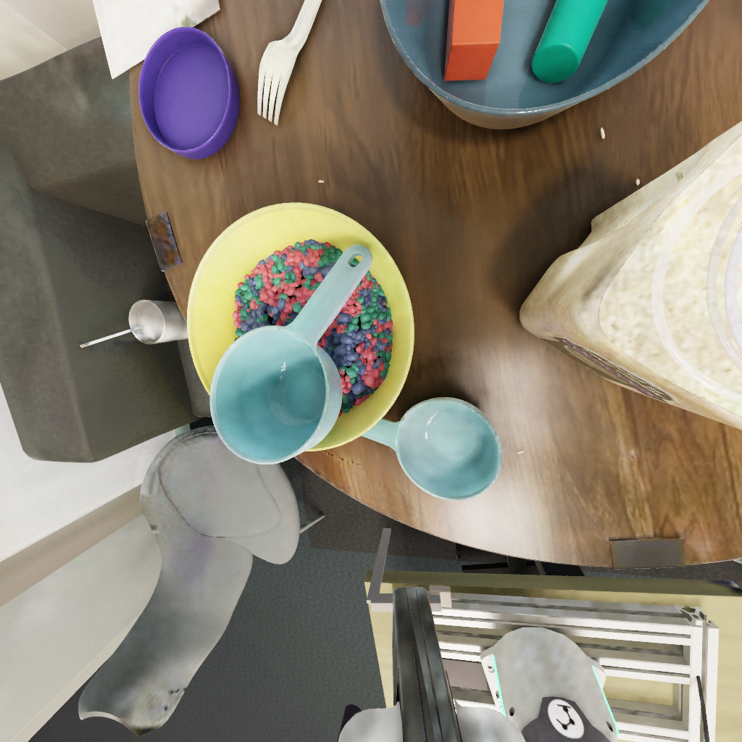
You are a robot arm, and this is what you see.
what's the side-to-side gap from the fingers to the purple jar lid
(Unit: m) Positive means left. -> +0.189
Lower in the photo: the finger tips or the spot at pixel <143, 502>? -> the finger tips
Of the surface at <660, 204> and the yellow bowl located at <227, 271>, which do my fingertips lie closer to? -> surface at <660, 204>
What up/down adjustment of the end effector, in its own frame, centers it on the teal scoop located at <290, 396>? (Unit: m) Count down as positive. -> -0.035
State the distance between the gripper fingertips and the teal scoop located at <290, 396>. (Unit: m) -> 0.185
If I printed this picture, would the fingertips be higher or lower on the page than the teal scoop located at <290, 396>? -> lower
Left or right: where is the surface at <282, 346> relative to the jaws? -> left
